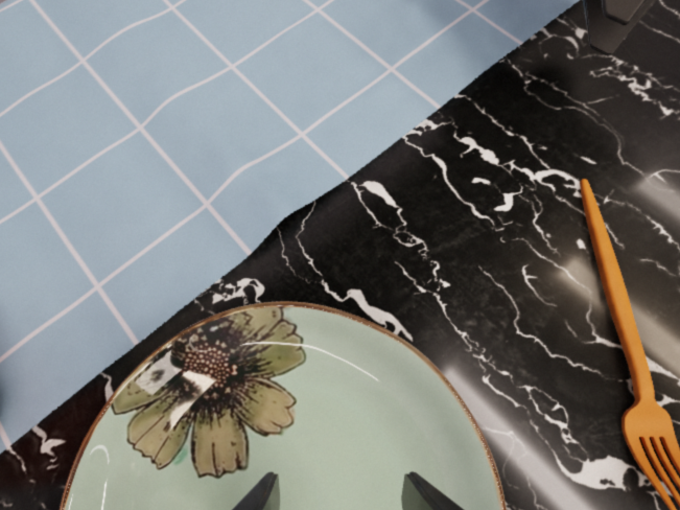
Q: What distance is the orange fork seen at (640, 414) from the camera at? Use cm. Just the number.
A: 22.6
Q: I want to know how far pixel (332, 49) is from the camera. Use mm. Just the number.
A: 325
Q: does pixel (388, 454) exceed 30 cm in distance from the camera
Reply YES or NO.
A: NO
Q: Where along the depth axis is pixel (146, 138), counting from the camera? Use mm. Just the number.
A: 301
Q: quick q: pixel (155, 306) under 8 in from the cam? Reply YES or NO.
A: NO
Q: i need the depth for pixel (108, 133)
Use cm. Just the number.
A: 30.3
